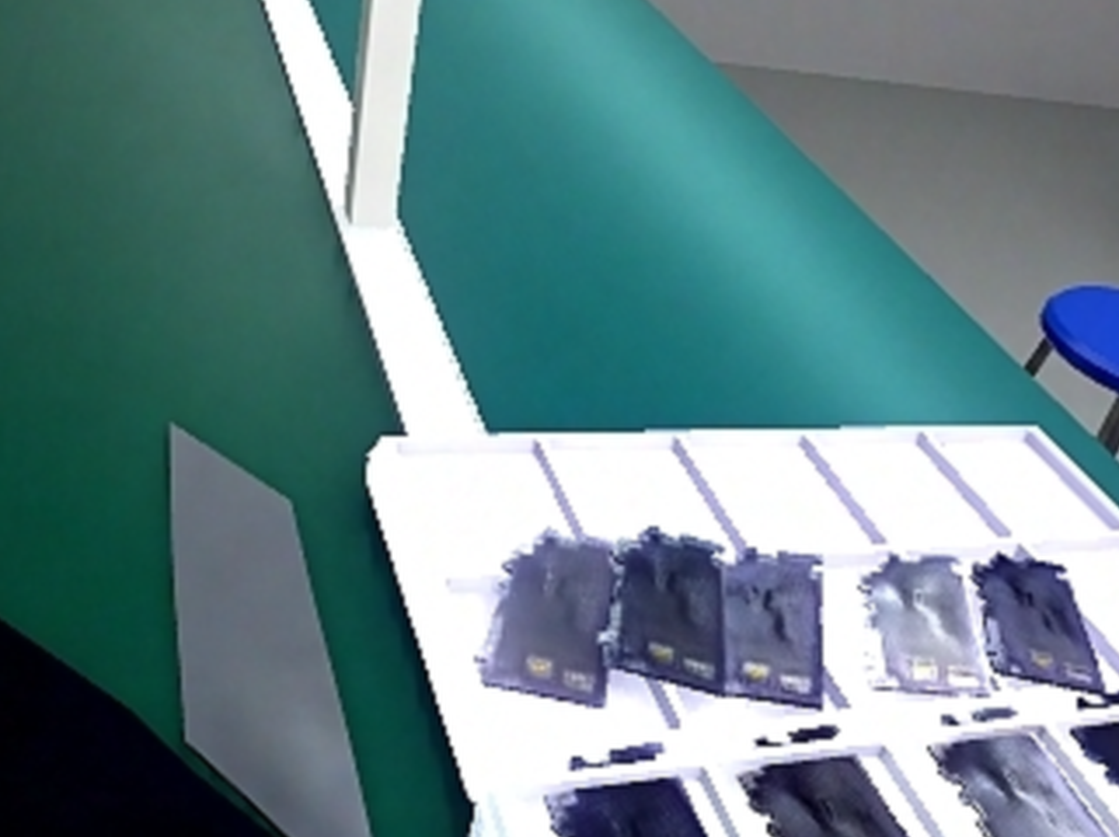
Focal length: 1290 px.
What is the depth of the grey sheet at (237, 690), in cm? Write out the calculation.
Real size ≈ 6.1 cm
Edges: (182, 704), (331, 668)
Size in the image = sqrt((331 - 182)^2 + (704 - 668)^2) = 153 px
Distance = focal length * real size / size in the image = 1290 * 6.1 / 153 = 51.4 cm
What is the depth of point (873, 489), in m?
0.705
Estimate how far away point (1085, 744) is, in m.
0.555
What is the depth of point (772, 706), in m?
0.547
